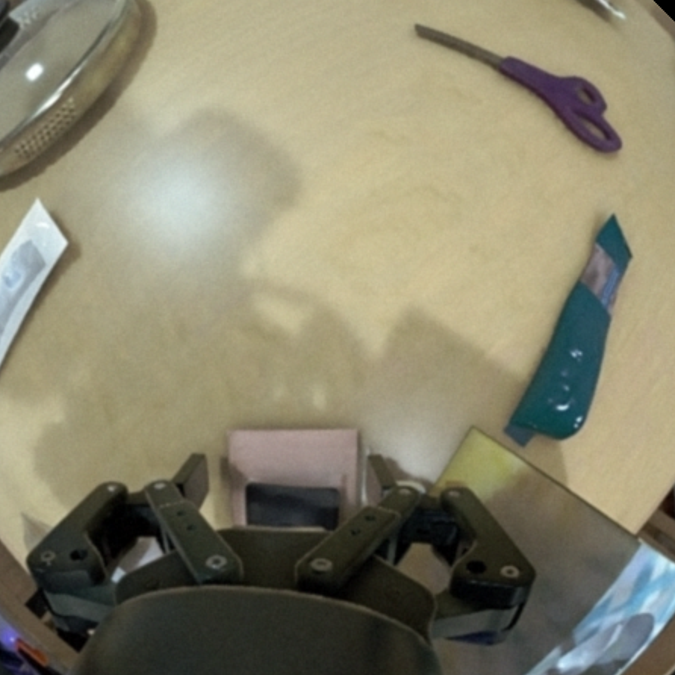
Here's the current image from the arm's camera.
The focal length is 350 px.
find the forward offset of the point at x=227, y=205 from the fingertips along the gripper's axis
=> 9 millimetres.
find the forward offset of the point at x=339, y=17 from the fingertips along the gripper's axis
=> 10 millimetres.
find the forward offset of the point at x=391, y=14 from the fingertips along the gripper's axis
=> 10 millimetres.
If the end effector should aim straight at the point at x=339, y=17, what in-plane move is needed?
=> Right by 33 millimetres, then up by 289 millimetres.
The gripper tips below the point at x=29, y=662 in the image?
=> No.
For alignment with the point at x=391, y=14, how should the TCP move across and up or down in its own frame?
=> Right by 70 millimetres, then up by 300 millimetres.
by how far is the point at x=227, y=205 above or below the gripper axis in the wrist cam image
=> Up by 138 millimetres.
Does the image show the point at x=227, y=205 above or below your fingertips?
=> Above.
